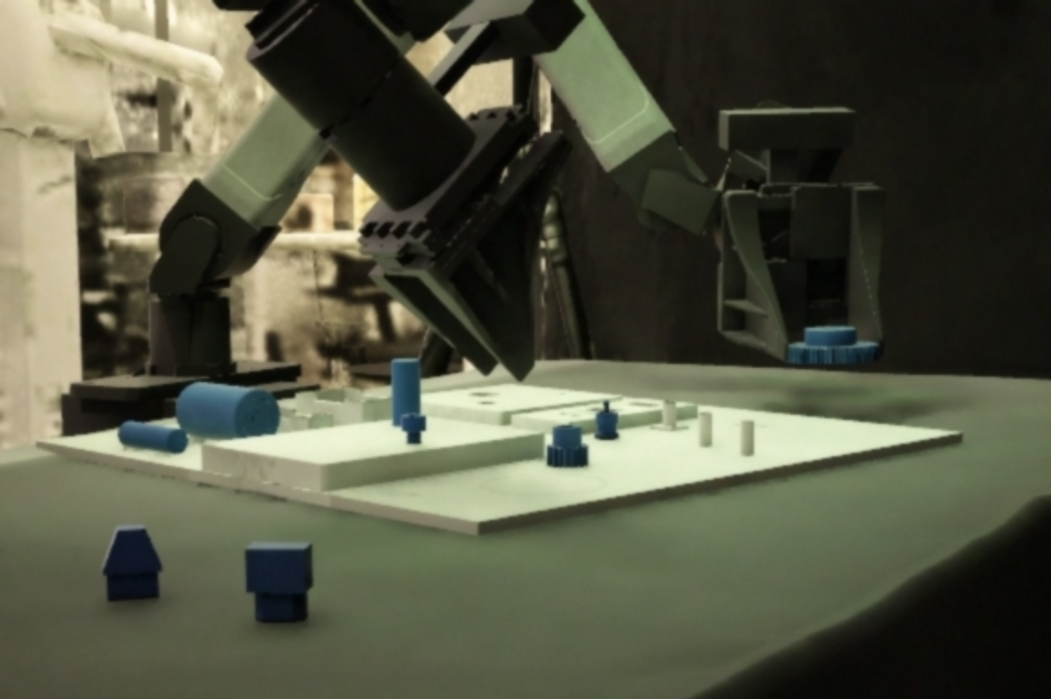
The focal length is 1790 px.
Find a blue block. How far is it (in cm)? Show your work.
Location: (285, 573)
Edge pixels: (279, 543), (279, 622)
Size in the image = 622 - 543 = 79 px
Physical size ~ 2.8 cm
Depth = focal length * physical size / size in the image = 1790 * 2.8 / 79 = 63.4 cm
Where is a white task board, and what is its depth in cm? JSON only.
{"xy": [515, 486], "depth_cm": 87.3}
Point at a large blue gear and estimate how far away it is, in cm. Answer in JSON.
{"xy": [845, 346], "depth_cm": 115.0}
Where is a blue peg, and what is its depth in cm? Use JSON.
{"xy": [412, 386], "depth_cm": 99.1}
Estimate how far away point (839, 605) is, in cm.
64.6
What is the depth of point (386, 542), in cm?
77.0
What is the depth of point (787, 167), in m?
1.257
